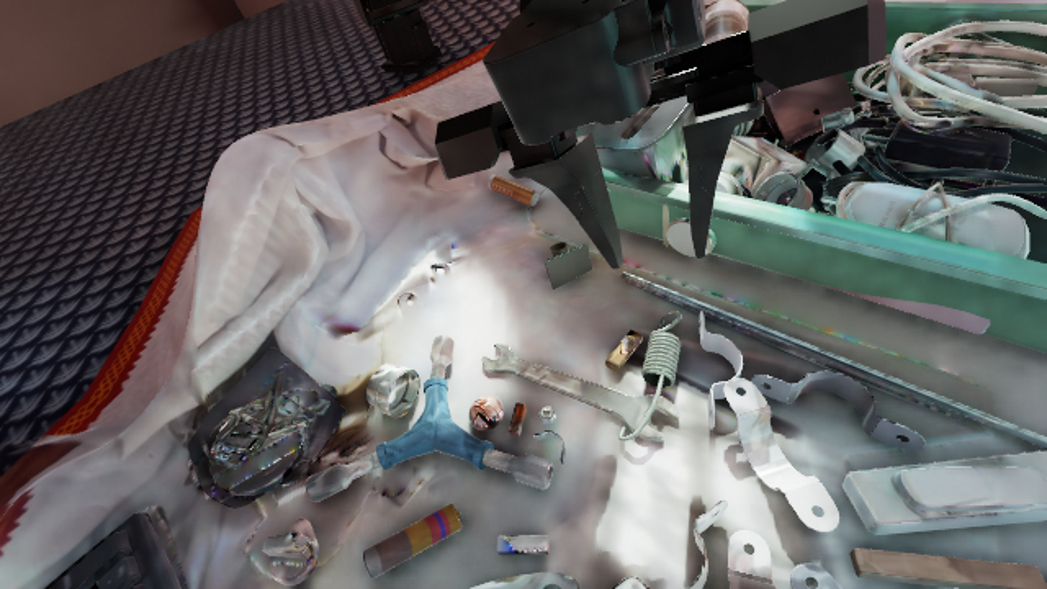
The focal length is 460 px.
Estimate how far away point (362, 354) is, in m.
0.321
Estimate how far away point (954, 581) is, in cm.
18.4
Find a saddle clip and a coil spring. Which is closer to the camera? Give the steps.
Saddle clip: pixel (745, 573), depth ≈ 20.5 cm
Coil spring: pixel (660, 349), depth ≈ 27.7 cm
Compare the depths: 20.5 < 27.7
Answer: saddle clip
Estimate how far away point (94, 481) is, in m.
0.283
